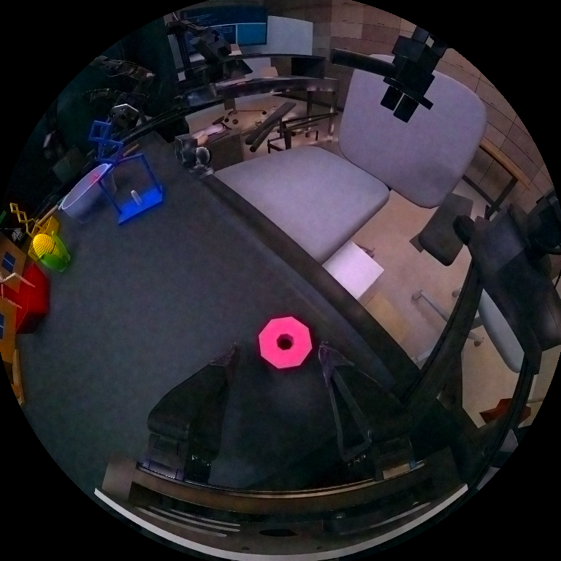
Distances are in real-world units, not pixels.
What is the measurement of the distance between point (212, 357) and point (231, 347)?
3.0 cm

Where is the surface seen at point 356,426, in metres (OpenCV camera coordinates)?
(0.043, 0.082, 0.086)

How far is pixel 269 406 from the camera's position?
0.123m

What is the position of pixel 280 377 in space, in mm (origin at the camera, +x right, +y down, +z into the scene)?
(0, 70, 133)

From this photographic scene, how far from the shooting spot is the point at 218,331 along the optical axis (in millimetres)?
149

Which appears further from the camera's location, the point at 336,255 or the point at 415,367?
the point at 336,255

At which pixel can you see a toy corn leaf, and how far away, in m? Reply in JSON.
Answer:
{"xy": [61, 265], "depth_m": 0.174}

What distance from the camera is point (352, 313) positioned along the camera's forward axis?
15.5 centimetres

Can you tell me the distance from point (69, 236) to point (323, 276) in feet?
1.479

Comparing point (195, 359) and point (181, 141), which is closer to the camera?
point (195, 359)

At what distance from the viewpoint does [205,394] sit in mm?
78

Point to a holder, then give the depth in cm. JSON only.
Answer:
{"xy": [155, 198], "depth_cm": 22.5}

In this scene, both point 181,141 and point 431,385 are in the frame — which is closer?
point 431,385

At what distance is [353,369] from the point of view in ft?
0.318

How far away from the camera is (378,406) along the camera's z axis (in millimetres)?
67

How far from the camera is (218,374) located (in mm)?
95

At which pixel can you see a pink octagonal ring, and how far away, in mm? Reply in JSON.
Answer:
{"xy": [282, 359], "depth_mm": 122}

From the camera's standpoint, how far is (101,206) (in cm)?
23.5

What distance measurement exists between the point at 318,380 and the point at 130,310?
183mm

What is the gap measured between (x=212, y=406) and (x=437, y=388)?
0.161 meters
